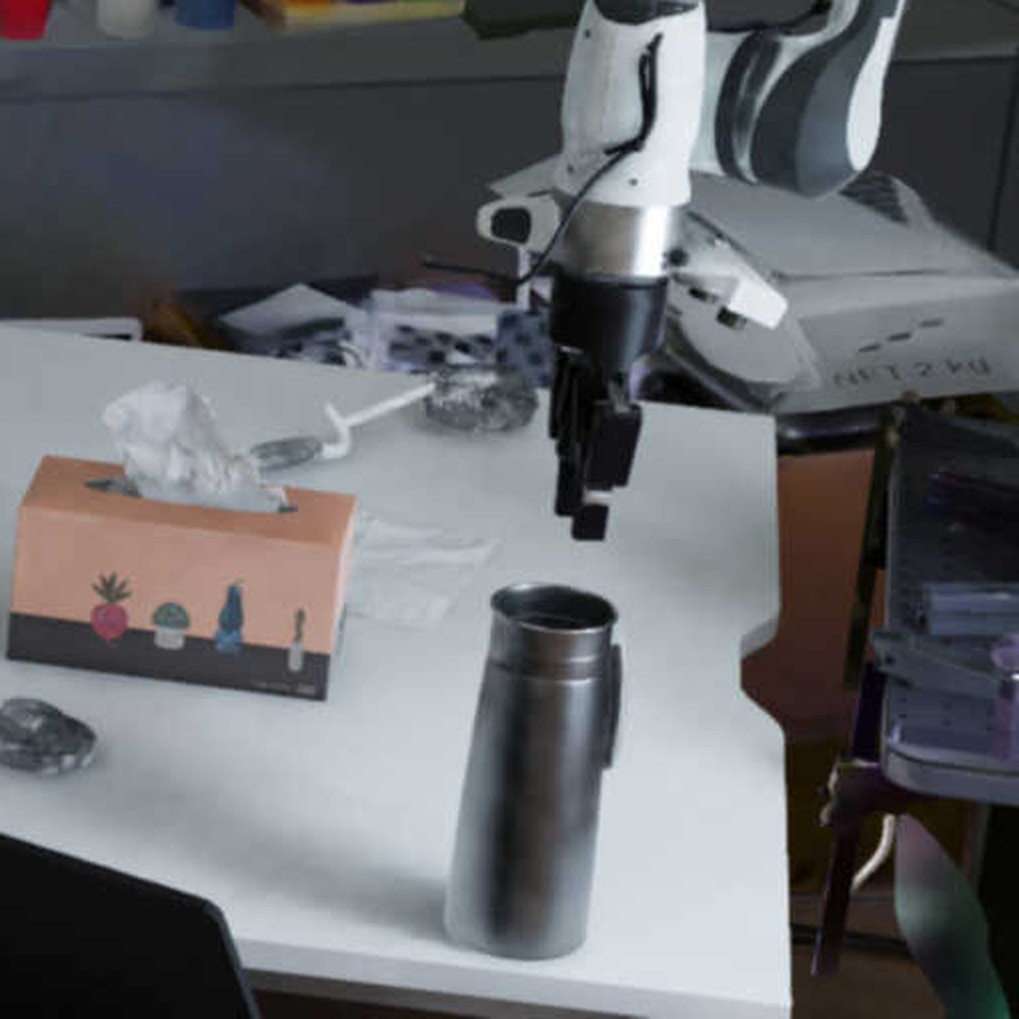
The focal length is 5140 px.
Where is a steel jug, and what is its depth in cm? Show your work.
Pixel: (581, 701)
Endpoints: (512, 960), (569, 587)
Span in the image = sqrt((569 - 512)**2 + (960 - 587)**2) = 377 px
Physical span ~ 24.6 cm
Depth = focal length * physical span / span in the image = 5140 * 24.6 / 377 = 335.4 cm
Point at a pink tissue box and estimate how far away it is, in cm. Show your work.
Pixel: (197, 581)
Endpoints: (14, 555), (346, 599)
Span in the image = sqrt((346 - 14)**2 + (599 - 555)**2) = 335 px
Physical span ~ 24.3 cm
Depth = focal length * physical span / span in the image = 5140 * 24.3 / 335 = 372.8 cm
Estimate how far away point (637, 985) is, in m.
3.326
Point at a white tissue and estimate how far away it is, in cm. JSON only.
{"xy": [419, 561], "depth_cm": 402.3}
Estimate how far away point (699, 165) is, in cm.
330.9
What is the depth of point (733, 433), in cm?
439.0
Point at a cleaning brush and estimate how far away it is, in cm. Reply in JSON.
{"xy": [475, 411], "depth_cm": 429.3}
